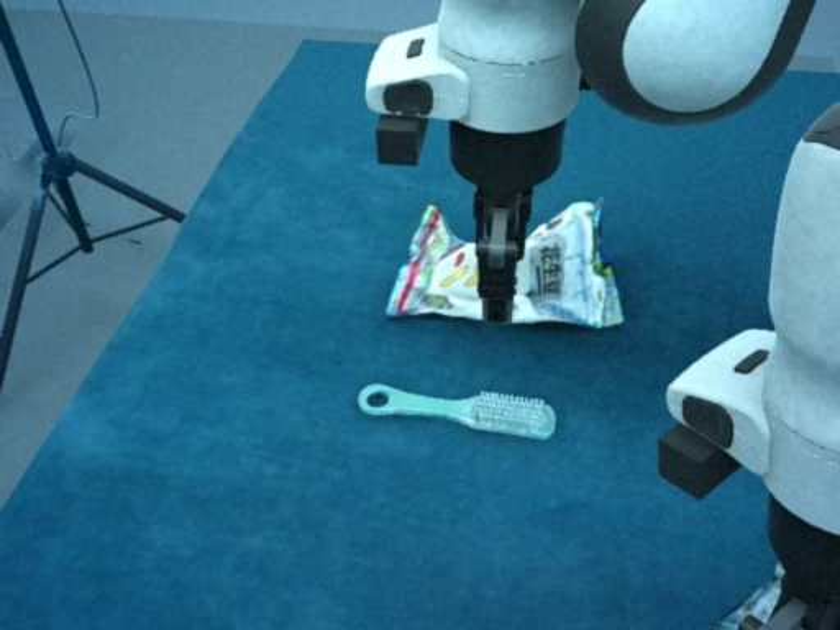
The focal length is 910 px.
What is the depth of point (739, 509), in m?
0.676
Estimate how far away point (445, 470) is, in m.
0.710
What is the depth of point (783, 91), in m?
1.084
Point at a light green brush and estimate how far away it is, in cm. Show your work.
Pixel: (481, 412)
Edges: (359, 392), (554, 421)
Apparent size = sqrt((554 - 359)**2 + (421 - 392)**2) = 197 px
True size ~ 16.1 cm
Distance from the camera = focal length * true size / apparent size = 910 * 16.1 / 197 = 74.4 cm
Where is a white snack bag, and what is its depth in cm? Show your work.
Pixel: (558, 281)
Edges: (552, 216), (566, 321)
Apparent size = sqrt((566 - 552)**2 + (321 - 216)**2) = 106 px
True size ~ 9.4 cm
Distance from the camera = focal length * true size / apparent size = 910 * 9.4 / 106 = 80.7 cm
